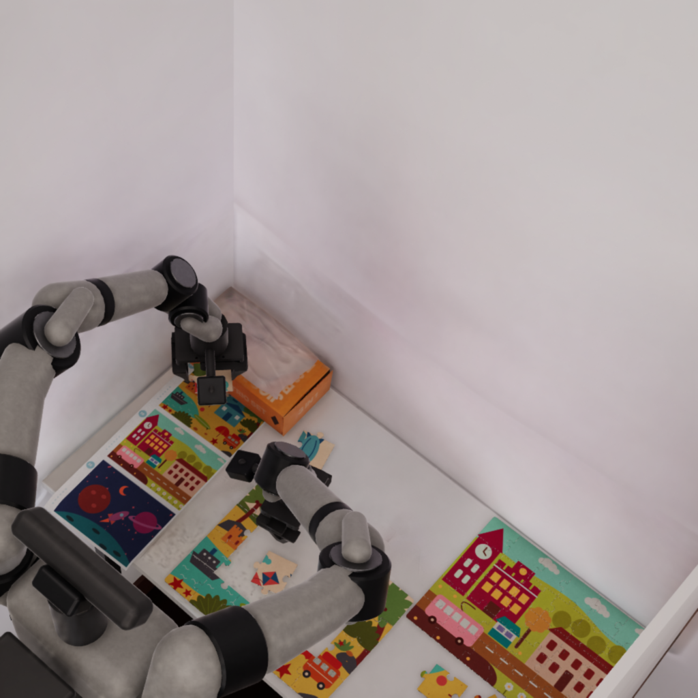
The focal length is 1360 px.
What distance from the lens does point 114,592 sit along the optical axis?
1.407 m

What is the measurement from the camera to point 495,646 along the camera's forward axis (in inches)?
81.49

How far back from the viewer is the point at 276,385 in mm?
2220

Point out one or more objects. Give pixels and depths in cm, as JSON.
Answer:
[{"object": "picture guide sheet", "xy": [146, 462], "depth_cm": 220.0}, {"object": "orange puzzle box", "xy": [277, 414], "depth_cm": 220.1}]

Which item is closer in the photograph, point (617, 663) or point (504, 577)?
point (617, 663)

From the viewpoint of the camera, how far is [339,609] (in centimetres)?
156.3

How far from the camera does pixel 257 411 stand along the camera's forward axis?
88.52 inches

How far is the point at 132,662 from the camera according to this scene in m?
1.516

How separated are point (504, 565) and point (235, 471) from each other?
0.455m

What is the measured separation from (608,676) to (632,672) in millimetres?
161

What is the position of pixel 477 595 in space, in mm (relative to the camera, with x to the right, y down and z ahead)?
(199, 382, 2114)

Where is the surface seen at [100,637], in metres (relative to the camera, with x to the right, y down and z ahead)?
(-0.278, 0.323, 1.528)

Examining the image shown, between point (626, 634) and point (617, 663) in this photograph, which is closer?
point (617, 663)

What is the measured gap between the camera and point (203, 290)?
196.8 centimetres

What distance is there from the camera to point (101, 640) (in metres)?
1.526

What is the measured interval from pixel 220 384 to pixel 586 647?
68.7 cm

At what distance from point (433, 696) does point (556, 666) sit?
195 millimetres

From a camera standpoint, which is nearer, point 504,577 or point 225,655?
point 225,655
